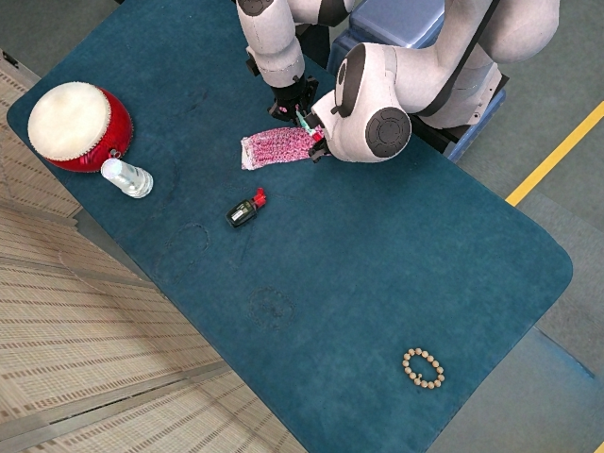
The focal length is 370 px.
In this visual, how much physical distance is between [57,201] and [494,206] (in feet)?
5.552

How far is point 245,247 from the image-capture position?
0.909 m

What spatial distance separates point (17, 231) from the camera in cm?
125.4

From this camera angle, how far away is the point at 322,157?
0.941m

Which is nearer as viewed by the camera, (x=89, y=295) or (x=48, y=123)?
(x=48, y=123)

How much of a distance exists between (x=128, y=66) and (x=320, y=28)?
1.850 ft

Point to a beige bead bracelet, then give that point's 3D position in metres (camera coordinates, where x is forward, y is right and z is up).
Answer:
[440,377], at (0.780, 0.288, -0.314)

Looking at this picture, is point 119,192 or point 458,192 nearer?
point 458,192

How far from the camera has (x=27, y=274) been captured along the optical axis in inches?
37.74

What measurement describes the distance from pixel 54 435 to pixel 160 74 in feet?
2.938

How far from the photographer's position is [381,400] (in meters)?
0.794

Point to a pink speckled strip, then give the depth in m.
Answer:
(285, 142), 0.961 m

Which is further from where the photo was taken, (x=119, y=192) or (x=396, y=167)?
(x=119, y=192)

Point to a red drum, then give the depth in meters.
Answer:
[75,116], 0.924 meters

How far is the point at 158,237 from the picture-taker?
37.07 inches

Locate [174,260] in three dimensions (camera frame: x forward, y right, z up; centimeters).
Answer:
(92.3, -31.5, -8.3)

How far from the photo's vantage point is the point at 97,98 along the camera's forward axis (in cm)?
92.9

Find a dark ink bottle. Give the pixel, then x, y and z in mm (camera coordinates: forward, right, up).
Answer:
(232, 216), at (897, -166, 24)

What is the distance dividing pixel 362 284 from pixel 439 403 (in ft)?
0.946

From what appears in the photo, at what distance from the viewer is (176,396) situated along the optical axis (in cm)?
90.8

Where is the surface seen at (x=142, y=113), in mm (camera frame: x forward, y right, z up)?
(1034, -442, 312)
